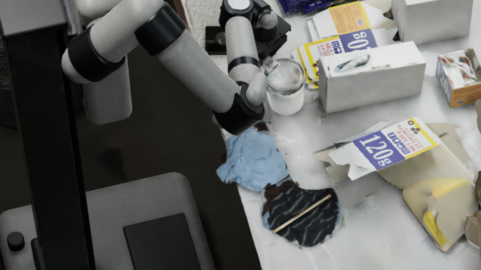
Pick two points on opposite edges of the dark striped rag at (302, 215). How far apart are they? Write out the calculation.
True span: about 16.2 cm
Edges: (263, 211), (341, 219)
Apparent span = sqrt((341 - 263)^2 + (219 - 211)^2) = 78 px
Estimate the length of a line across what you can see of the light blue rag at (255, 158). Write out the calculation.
True span: about 13.8 cm
Edges: (218, 177), (277, 148)
Apparent span = sqrt((277 - 218)^2 + (177 - 148)^2) = 66 px
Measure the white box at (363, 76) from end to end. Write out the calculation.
True span: about 23.1 cm
Edges: (318, 86), (425, 64)
Apparent span = sqrt((425 - 318)^2 + (86 - 64)^2) = 109 px
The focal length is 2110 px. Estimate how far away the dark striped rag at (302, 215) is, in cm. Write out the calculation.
Depth = focal length * true span / apparent span = 2110 * 16.2 / 78 = 438.2 cm
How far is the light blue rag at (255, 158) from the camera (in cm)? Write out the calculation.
Depth = focal length * true span / apparent span = 2110 * 13.8 / 66 = 441.2 cm
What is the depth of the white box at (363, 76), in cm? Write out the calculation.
Depth = focal length * true span / apparent span = 2110 * 23.1 / 109 = 447.2 cm
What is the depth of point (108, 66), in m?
3.942
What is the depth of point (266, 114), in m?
4.484
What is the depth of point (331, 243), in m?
4.301
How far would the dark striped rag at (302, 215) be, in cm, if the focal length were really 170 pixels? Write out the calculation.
Depth = focal length * true span / apparent span = 170 * 16.2 / 78 = 35.3 cm
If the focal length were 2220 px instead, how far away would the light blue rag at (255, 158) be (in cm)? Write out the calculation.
Depth = focal length * true span / apparent span = 2220 * 13.8 / 66 = 464.2 cm
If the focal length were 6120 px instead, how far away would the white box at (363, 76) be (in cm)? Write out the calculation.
Depth = focal length * true span / apparent span = 6120 * 23.1 / 109 = 1297.0 cm
